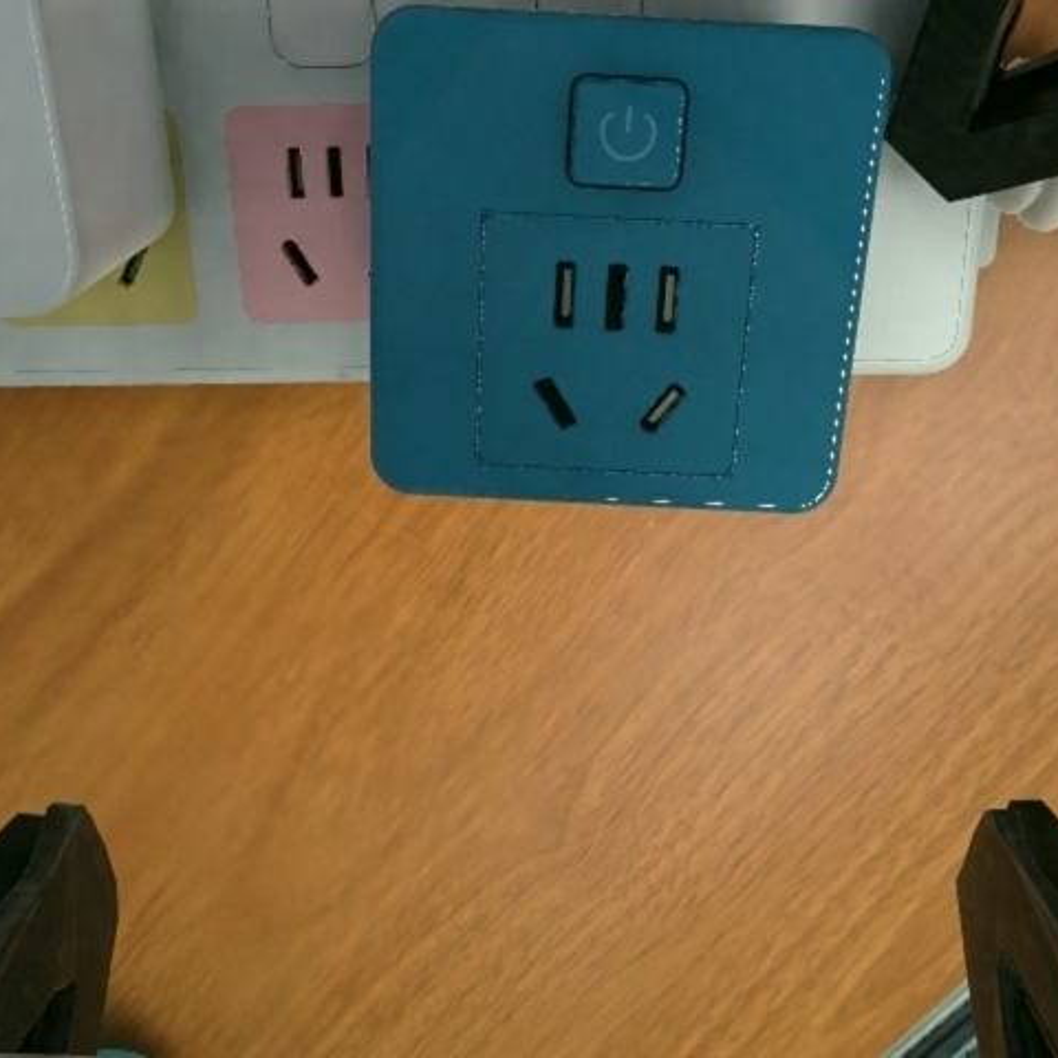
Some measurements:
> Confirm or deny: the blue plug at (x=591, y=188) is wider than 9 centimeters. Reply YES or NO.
NO.
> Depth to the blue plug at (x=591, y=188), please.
15.7 centimeters.
